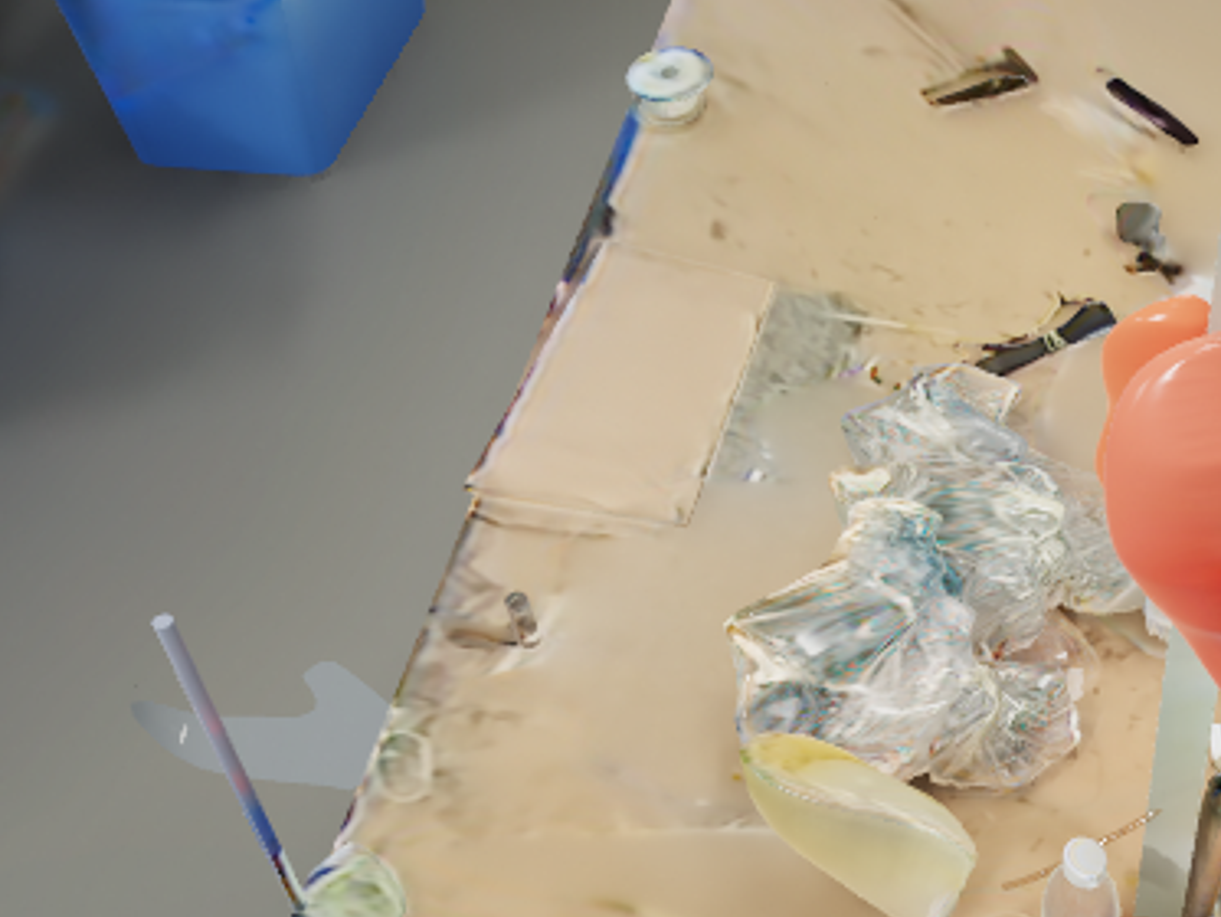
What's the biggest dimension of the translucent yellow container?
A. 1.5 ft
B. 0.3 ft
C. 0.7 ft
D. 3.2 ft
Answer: C.
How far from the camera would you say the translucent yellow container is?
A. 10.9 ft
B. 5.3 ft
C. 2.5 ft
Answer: B.
